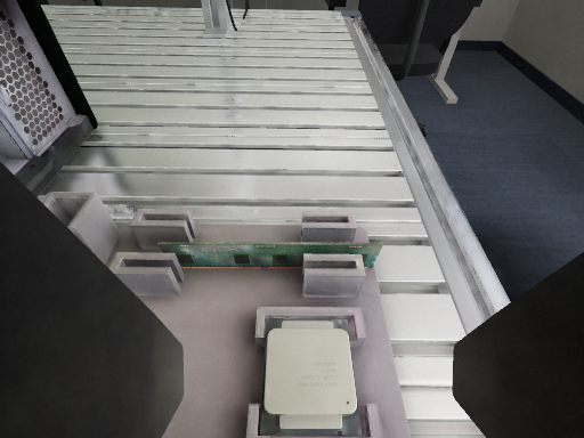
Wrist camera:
In order to align with pixel (215,349), should the arm translate left or right?
Answer:
left
What move in the gripper's own frame would carry the fingertips to the green ram stick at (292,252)? Measure in millimeters. Digits only. Count right and up and forward as positive.
Answer:
-5, 4, 125
In which direction and by how much should the end effector translate sideways to align with pixel (186,408)? Measure in millimeters. Digits only. Positive means right.
Answer:
-57
How far ahead of your fingertips is the silver cpu chip, counting only the way the gripper faces? Measure in millimeters. Digits only.
Answer:
78
Relative to my fingertips, how far to the side is pixel (2,72)? Measure in millimeters. Digits only. Count right as positive.
Answer:
-227
How far must the jaws travel forward to reach the level of pixel (2,72)? Measure in millimeters. Digits only.
Answer:
179
Is the pointing axis of your fingers within 25 millimeters of the silver cpu chip? Write 1 for yes and 0 for no.
Answer:
0
